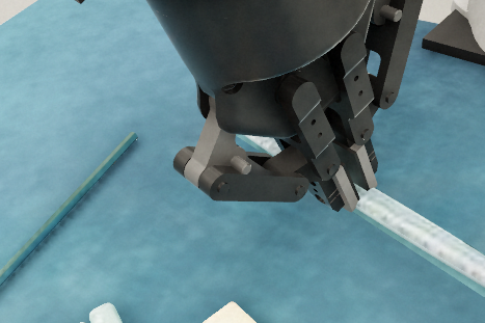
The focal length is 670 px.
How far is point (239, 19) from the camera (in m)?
0.20
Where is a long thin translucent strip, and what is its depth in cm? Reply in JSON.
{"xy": [470, 273], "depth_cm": 28.2}
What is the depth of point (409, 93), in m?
0.46
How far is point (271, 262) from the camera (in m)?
0.37
